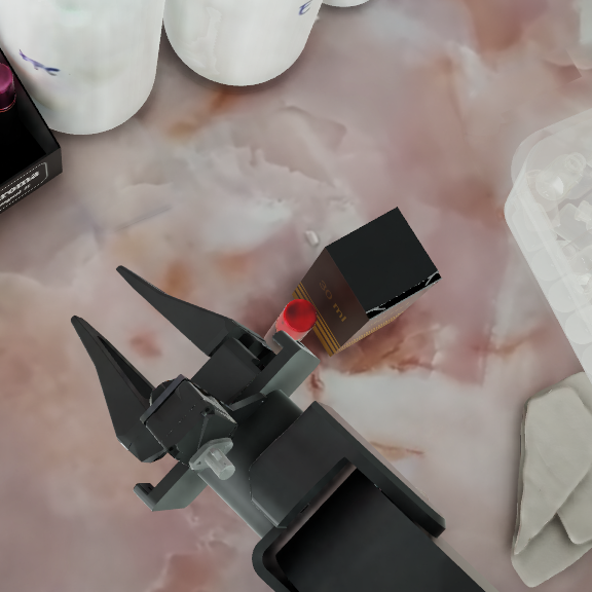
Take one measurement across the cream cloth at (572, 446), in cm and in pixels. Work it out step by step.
Actual size ≈ 12.3 cm
Edge pixels: (562, 570), (579, 372)
Apparent size = √((579 − 562)² + (570 − 372)²) = 199 px
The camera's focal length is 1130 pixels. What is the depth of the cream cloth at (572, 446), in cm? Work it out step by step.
Distance from the camera = focal length × actual size / apparent size = 1130 × 12.3 / 199 = 69.8 cm
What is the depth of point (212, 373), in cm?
51.7
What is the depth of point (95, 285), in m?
0.690
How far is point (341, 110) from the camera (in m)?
0.738
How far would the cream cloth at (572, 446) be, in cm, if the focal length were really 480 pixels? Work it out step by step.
Distance from the camera = focal length × actual size / apparent size = 480 × 12.3 / 199 = 29.7 cm
